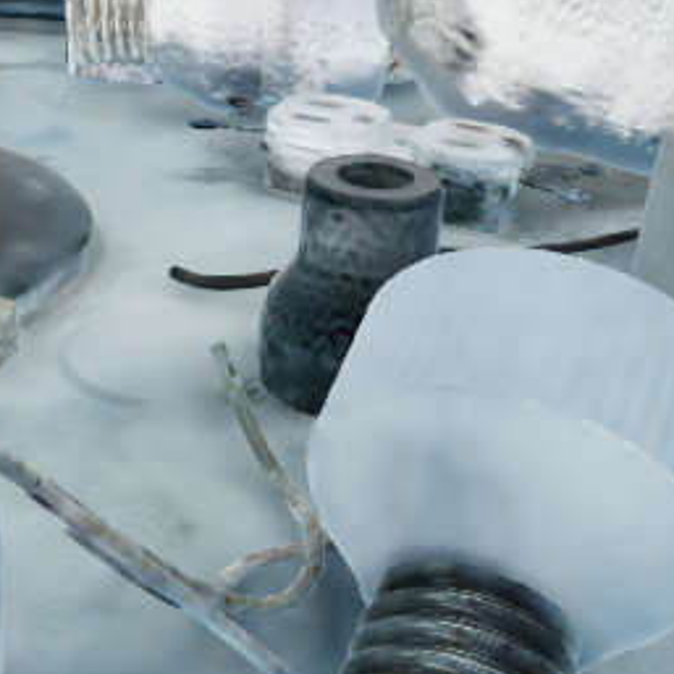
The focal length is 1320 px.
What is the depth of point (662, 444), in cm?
14.6
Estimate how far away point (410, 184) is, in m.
0.228
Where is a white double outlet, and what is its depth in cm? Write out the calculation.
Position in the image: (297, 137)
Opposite edges: (188, 118), (589, 198)
Size in the image = sqrt((589 - 188)^2 + (198 - 118)^2) = 409 px
True size ≈ 10.4 cm
Distance from the camera = focal length * true size / size in the image = 1320 * 10.4 / 409 = 33.6 cm
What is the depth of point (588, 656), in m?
0.156
